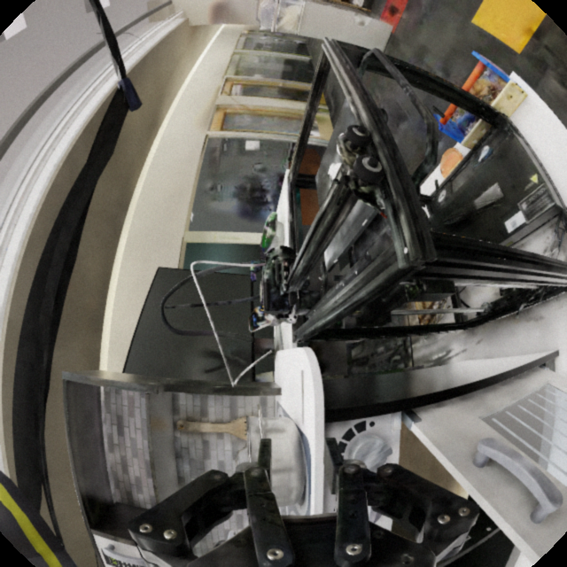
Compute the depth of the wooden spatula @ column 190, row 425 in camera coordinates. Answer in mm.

About 415 millimetres.

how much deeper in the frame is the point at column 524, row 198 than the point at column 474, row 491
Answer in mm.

It's 215 millimetres farther away.

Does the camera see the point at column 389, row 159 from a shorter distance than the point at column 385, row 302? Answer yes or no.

yes

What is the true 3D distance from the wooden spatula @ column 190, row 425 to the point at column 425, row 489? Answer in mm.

Best guess: 449 millimetres.

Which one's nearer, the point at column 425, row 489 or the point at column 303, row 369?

That's the point at column 425, row 489.

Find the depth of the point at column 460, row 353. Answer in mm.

The depth is 592 millimetres.

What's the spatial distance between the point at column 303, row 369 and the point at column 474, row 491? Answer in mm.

I get 199 millimetres.

